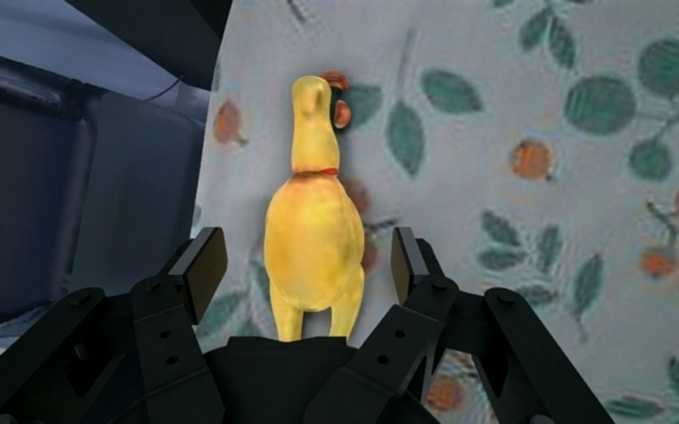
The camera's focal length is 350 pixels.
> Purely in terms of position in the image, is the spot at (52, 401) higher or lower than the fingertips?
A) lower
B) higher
A)
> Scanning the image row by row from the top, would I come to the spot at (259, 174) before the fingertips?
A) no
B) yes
B)
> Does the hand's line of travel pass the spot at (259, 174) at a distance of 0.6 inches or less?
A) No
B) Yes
A)
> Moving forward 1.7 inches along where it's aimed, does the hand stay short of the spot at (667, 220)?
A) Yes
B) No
B)
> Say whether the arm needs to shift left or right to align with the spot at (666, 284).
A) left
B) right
B)
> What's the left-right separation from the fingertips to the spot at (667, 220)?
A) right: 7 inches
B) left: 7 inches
A)
